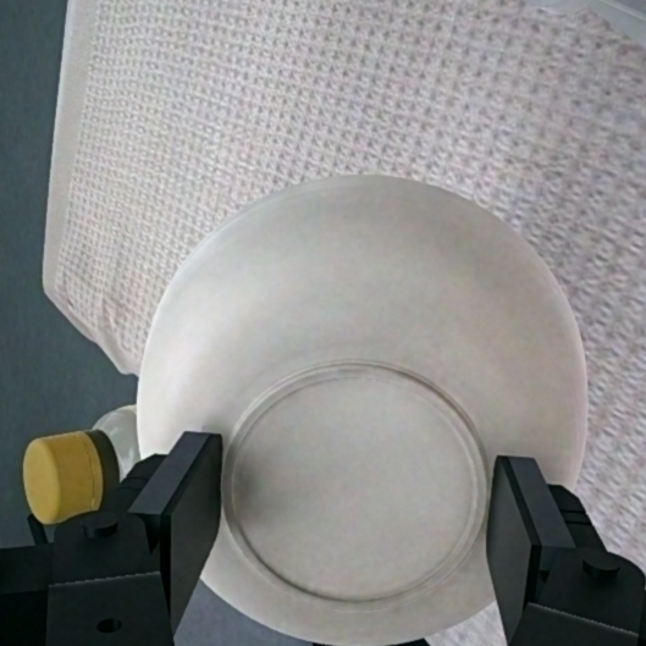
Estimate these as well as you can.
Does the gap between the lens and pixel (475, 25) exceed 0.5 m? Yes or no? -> no
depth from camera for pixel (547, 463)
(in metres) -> Roughly 0.154 m.
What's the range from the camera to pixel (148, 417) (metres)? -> About 0.167 m.
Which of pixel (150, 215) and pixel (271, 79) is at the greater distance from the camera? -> Farther: pixel (150, 215)
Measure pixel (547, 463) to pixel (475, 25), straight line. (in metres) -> They're about 0.271 m apart.
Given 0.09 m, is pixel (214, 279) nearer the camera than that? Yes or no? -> no
